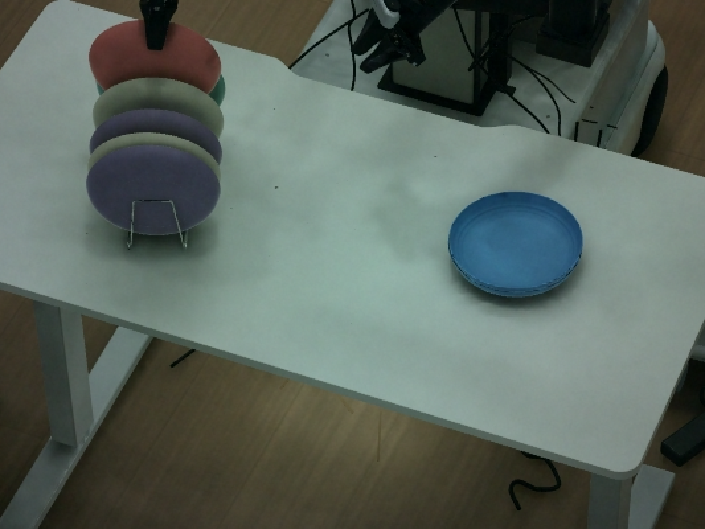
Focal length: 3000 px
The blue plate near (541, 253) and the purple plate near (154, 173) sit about 59 cm from each other.
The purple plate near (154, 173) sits 439 cm from the camera.
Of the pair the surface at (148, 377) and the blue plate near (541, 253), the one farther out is the surface at (148, 377).
